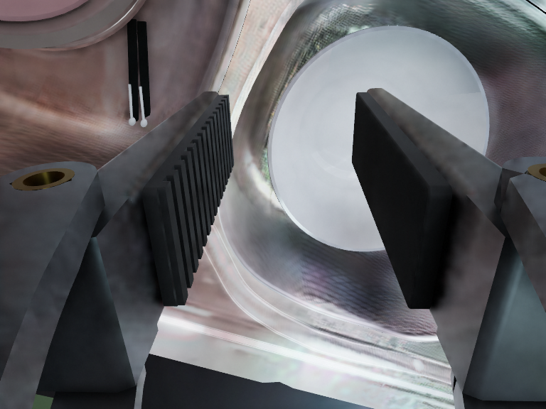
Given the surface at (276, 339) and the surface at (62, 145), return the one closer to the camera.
the surface at (276, 339)
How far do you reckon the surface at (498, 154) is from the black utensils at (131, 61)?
about 37.0 cm
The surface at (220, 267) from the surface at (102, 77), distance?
about 23.0 cm
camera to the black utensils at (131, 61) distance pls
about 37.3 cm
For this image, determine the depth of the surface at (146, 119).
about 39.3 cm
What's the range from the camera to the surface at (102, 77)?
about 37.8 cm
